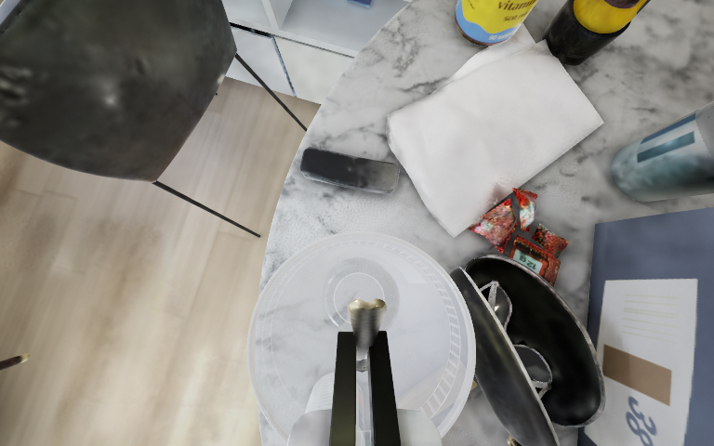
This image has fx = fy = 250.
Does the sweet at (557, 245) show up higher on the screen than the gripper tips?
yes
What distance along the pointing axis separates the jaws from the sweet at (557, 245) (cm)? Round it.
about 15 cm
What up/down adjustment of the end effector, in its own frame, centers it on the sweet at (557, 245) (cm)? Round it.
down by 5 cm
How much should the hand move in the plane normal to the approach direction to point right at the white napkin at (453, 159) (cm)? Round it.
right by 11 cm, up by 2 cm
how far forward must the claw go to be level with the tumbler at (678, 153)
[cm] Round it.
about 16 cm
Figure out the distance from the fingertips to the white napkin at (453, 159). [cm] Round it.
about 24 cm
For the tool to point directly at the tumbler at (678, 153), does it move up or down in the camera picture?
up
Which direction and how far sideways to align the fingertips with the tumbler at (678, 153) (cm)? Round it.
right by 28 cm
